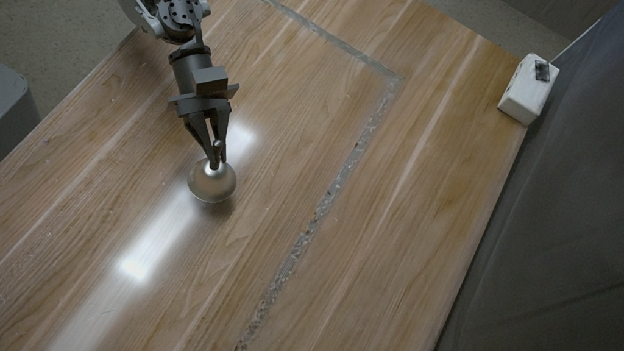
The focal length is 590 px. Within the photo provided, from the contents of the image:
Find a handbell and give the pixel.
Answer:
(211, 183)

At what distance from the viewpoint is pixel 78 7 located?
2105 mm

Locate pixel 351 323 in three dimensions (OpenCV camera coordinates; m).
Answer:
(0.063, 0.233, 0.923)

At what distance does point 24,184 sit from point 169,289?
0.28m

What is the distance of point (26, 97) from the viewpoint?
5.490 feet

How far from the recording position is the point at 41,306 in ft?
2.75

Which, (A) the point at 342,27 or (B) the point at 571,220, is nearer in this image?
(B) the point at 571,220

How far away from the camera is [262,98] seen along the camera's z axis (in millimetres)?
1068

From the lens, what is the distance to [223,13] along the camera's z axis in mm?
1132

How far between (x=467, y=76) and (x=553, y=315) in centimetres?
64.5

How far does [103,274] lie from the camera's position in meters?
0.88

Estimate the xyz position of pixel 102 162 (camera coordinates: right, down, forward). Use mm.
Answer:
(-341, -21, 950)

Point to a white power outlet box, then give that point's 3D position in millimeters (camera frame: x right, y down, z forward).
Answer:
(535,93), at (440, -161, 1151)

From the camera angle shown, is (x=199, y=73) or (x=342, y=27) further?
(x=342, y=27)

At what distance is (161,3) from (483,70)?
2.255 ft

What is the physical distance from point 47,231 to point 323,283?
431 mm

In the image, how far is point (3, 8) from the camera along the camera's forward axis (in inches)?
80.23

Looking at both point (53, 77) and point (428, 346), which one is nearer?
point (428, 346)

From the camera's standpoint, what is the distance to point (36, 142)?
0.94m
